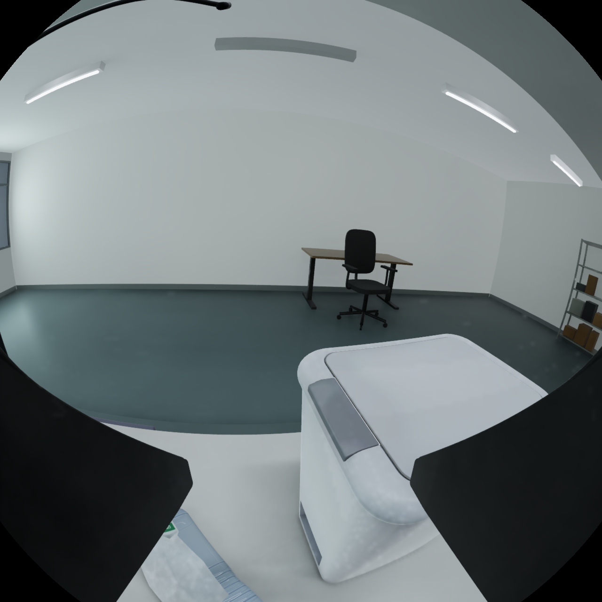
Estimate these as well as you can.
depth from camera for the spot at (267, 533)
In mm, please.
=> Roughly 306 millimeters from the viewpoint.
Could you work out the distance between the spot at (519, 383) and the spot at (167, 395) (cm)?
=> I get 191.3 centimeters.
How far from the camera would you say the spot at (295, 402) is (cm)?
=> Its depth is about 169.6 centimeters.
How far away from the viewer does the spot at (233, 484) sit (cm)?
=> The depth is 39.7 centimeters.
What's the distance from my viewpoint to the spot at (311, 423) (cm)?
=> I'd estimate 21.2 centimeters.
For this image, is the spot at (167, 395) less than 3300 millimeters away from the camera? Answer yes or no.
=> Yes
